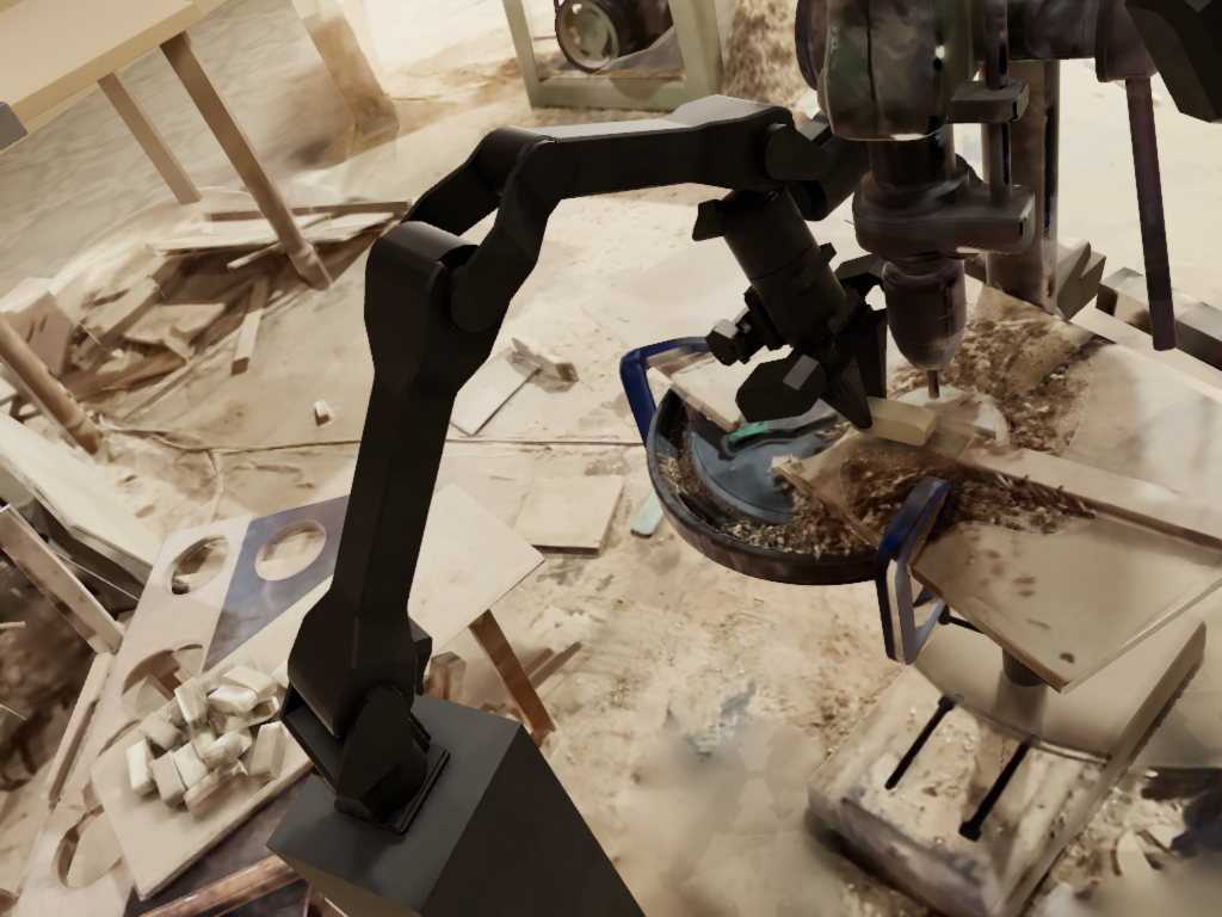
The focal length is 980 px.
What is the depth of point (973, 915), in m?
1.134
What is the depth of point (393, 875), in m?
0.641
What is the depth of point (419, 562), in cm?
117.8
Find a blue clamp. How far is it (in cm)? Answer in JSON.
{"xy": [896, 607], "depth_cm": 71.5}
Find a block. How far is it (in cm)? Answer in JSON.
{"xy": [269, 734], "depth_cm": 102.8}
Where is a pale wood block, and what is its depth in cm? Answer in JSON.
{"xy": [908, 423], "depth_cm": 75.6}
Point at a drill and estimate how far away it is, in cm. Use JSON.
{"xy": [932, 241], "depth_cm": 61.3}
